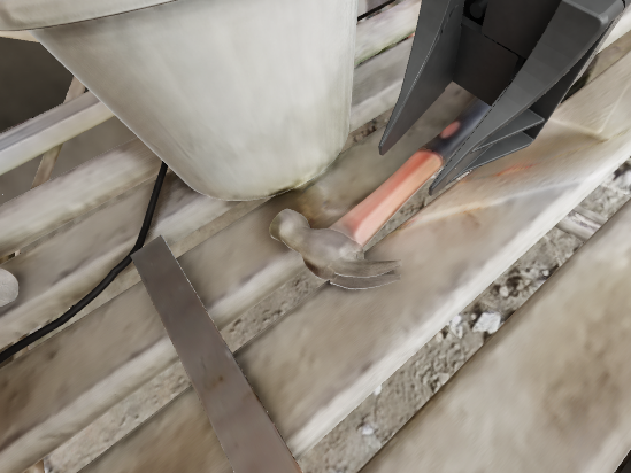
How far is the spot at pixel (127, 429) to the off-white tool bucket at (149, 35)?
Straight line: 131 cm.
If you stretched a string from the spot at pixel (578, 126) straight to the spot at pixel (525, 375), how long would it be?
The distance is about 22 cm.
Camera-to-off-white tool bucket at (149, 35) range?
I'd estimate 17 cm.
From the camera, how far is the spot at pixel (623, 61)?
30 cm from the camera.
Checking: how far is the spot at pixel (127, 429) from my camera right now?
About 115 cm.
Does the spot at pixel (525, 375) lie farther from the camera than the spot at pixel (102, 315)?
nope
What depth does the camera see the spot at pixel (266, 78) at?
The depth is 20 cm.
